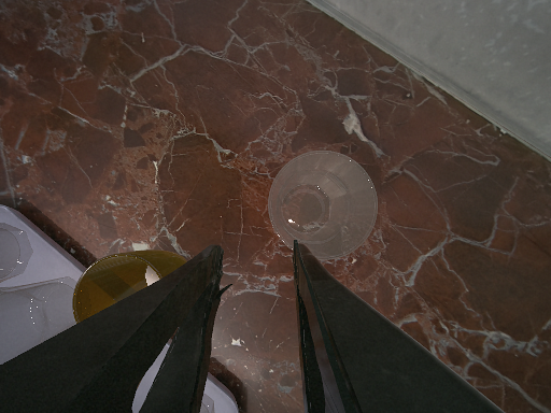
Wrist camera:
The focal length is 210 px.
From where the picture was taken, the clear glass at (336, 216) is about 21.8 centimetres away.
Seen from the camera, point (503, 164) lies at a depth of 25.2 centimetres.
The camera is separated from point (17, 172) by 24.3 centimetres.
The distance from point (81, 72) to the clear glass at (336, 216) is 35.0 centimetres.
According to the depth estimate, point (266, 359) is 23.6 centimetres from the camera.
